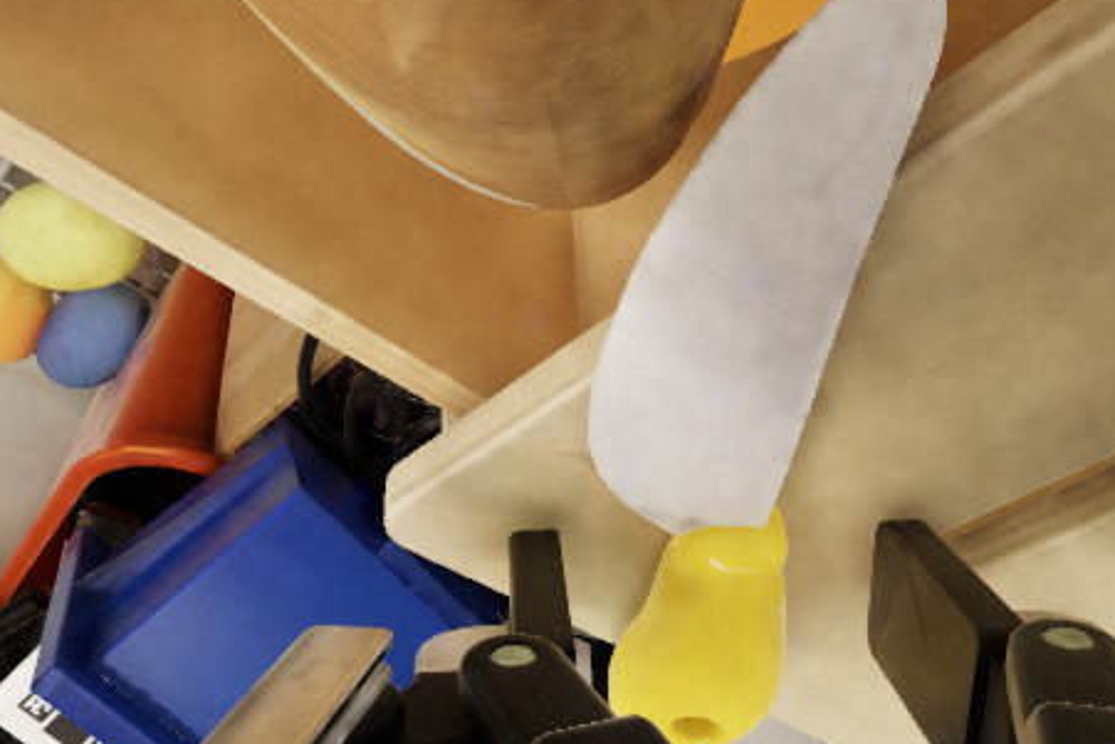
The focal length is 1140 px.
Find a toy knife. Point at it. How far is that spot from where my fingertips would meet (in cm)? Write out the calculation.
Where the fingertips would meet: pixel (712, 575), depth ≈ 17.4 cm
Toy knife: pixel (720, 423), depth ≈ 13.9 cm
Ahead = object depth - fingertip depth = 13.9 - 17.4 = -3.5 cm
Right of the fingertips ≈ -0.5 cm
Down from the fingertips ≈ -2.2 cm
Distance = sqrt(ahead^2 + right^2 + down^2) = sqrt((-3.5)^2 + (-0.5)^2 + (-2.2)^2) = 4.2 cm
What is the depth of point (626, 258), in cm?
18.5
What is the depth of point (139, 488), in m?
0.618
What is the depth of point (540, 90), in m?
0.092
